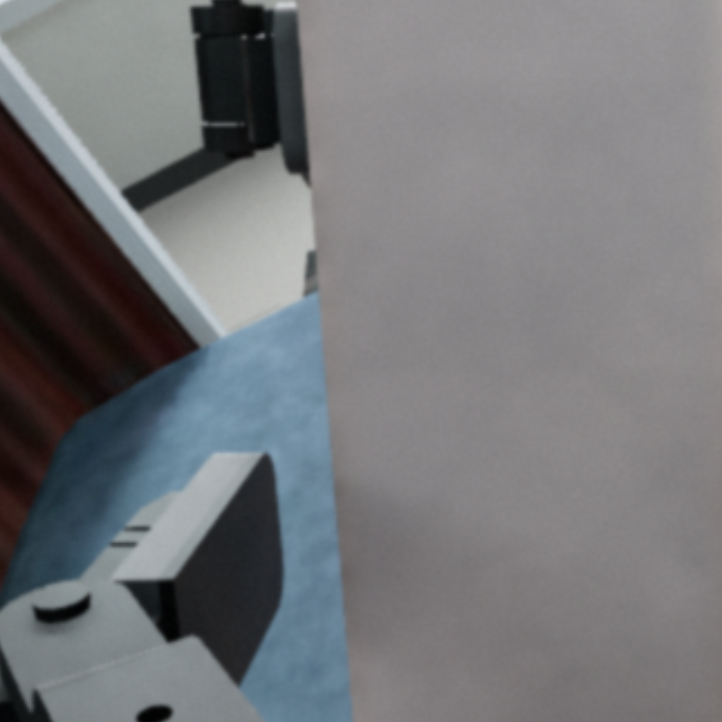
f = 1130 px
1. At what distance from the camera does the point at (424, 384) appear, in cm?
Approximately 14.8 cm.
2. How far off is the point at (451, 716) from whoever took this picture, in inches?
Close to 6.3 in.
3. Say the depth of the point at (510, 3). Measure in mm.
It's 132 mm away.
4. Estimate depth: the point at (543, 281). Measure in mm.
Looks like 141 mm.
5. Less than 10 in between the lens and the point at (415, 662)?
Yes
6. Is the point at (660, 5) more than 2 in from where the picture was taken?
Yes
